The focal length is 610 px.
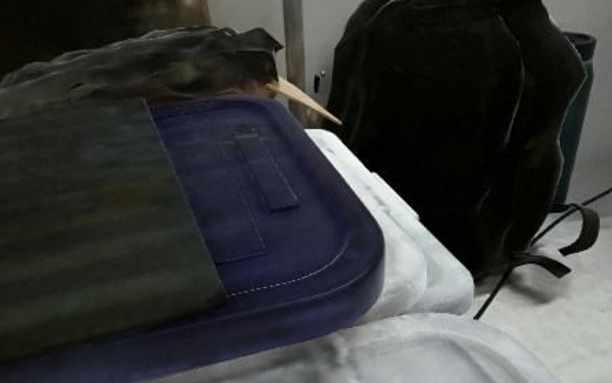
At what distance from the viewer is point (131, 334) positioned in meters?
0.25

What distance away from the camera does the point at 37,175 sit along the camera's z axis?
38.5cm

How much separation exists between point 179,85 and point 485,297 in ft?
1.76

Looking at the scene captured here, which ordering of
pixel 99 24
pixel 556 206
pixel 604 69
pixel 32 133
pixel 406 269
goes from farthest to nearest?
pixel 604 69, pixel 556 206, pixel 99 24, pixel 32 133, pixel 406 269

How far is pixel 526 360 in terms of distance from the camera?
31.0 cm

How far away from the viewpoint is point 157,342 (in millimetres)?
247

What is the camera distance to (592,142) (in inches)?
47.36

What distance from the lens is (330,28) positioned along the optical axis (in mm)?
881

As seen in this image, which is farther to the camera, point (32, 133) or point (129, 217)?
point (32, 133)

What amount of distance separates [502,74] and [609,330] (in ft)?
1.17

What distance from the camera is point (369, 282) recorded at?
28.1 cm

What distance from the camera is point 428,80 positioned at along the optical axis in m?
0.76

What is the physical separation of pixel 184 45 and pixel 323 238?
37.4 centimetres

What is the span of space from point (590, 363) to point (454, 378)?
52.9 centimetres

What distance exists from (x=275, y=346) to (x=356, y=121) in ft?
1.88

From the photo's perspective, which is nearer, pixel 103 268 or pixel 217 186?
pixel 103 268

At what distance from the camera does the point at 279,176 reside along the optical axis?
1.228ft

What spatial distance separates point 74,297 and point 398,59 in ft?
1.92

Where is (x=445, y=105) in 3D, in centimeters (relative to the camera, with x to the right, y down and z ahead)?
(17.3, -10.8, 77.2)

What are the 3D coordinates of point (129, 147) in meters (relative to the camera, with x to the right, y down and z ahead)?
(-0.124, -0.031, 0.420)

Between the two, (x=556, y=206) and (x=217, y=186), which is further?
(x=556, y=206)

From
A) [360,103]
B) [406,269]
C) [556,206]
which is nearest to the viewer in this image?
[406,269]

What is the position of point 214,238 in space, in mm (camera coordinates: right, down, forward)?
(-48, 25, 318)
